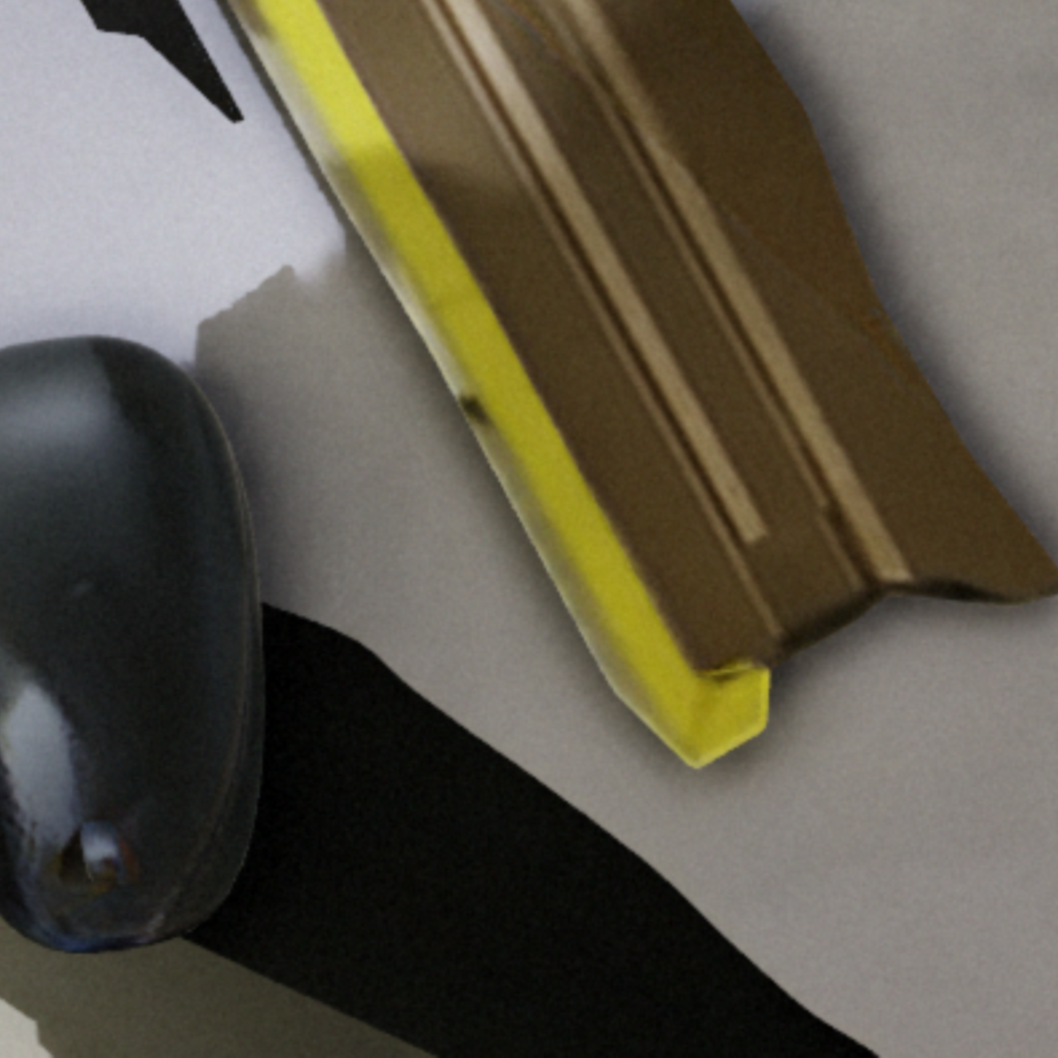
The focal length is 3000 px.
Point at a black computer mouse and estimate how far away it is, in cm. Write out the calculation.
Location: (111, 799)
Endpoints: (41, 340), (128, 950)
Apparent size = √((128 - 41)² + (950 - 340)²) = 616 px
True size ≈ 10.2 cm
Depth = focal length × true size / apparent size = 3000 × 10.2 / 616 = 49.7 cm
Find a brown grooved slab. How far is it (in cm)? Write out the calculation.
Location: (499, 22)
Endpoints: (415, 325), (803, 108)
Apparent size = √((803 - 415)² + (325 - 108)²) = 445 px
True size ≈ 7.7 cm
Depth = focal length × true size / apparent size = 3000 × 7.7 / 445 = 51.9 cm
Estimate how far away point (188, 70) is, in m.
0.484
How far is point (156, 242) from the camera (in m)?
0.520
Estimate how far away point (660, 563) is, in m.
0.512
